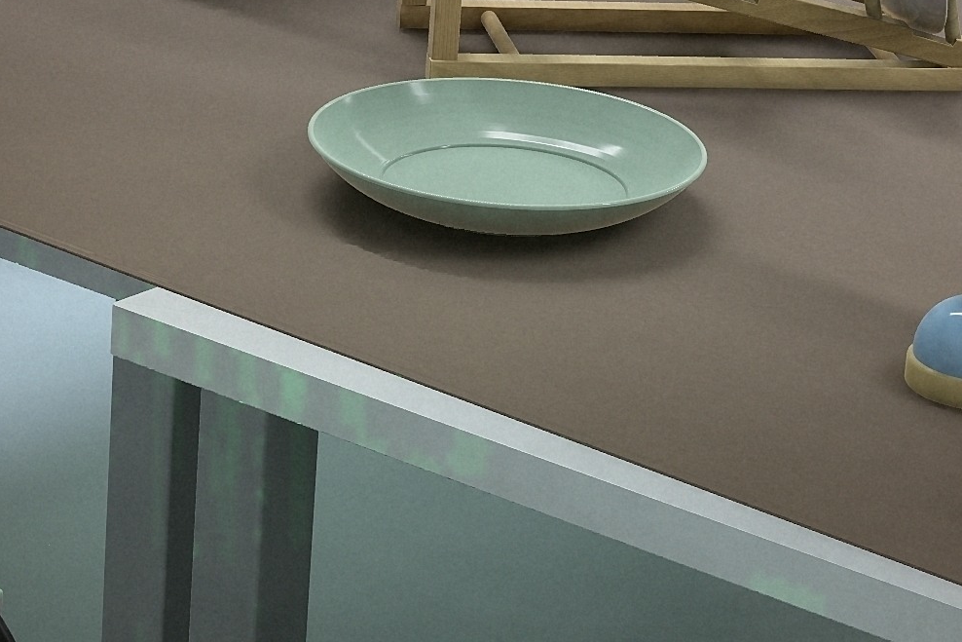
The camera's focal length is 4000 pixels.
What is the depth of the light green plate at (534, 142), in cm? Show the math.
Actual size ≈ 19.2 cm
Edge pixels: (312, 145), (703, 169)
Size in the image = √((703 − 312)² + (169 − 145)²) = 392 px
Depth = focal length × actual size / size in the image = 4000 × 19.2 / 392 = 195.9 cm
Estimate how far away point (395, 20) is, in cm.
224.7
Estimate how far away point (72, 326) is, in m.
3.828
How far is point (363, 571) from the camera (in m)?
3.357
